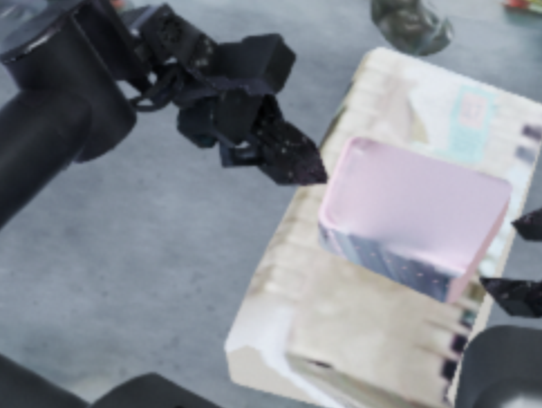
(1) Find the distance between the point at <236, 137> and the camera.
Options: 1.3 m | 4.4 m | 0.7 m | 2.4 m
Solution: 1.3 m
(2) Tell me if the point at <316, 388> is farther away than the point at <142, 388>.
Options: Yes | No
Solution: Yes
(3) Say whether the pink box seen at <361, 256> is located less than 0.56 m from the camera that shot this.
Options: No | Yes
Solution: No
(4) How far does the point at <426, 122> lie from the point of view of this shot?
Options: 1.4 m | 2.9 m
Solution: 1.4 m
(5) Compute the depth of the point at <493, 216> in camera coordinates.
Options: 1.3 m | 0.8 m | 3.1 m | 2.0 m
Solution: 1.3 m
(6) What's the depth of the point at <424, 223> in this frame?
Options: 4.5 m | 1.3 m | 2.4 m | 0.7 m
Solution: 1.3 m
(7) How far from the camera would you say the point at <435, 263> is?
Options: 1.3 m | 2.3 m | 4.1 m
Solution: 1.3 m
